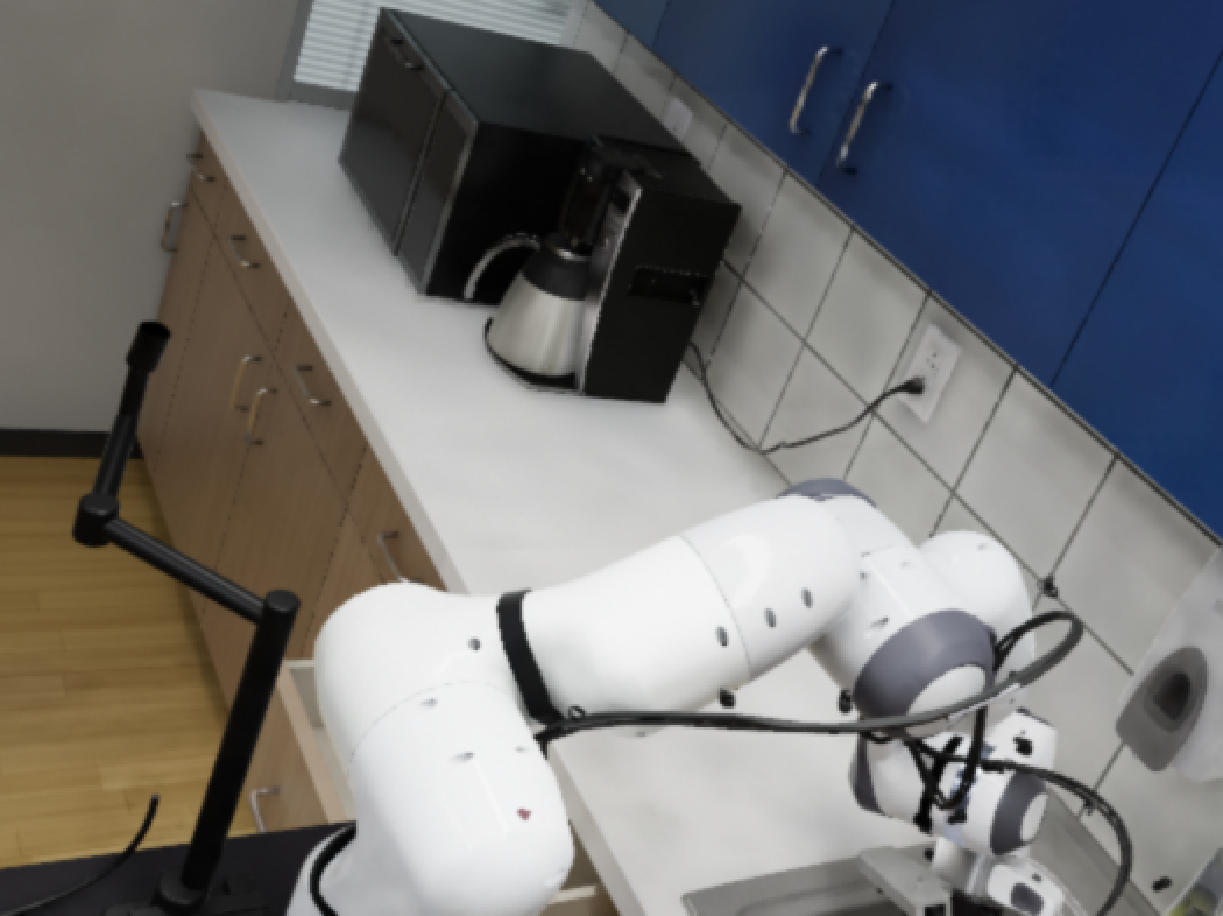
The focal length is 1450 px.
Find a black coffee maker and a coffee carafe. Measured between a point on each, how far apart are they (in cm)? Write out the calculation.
Black coffee maker: pixel (634, 304), depth ≈ 221.0 cm
Coffee carafe: pixel (529, 318), depth ≈ 221.6 cm
Difference across the image ≈ 16.2 cm
Depth difference = 221.6 - 221.0 = 0.6 cm
Distance = √(difference across the image² + depth difference²) = √(16.2² + 0.6²) = 16.2 cm
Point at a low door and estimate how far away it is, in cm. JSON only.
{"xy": [201, 458], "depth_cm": 268.4}
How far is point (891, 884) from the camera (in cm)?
137.7
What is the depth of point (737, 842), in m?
1.518
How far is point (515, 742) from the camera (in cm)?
86.1
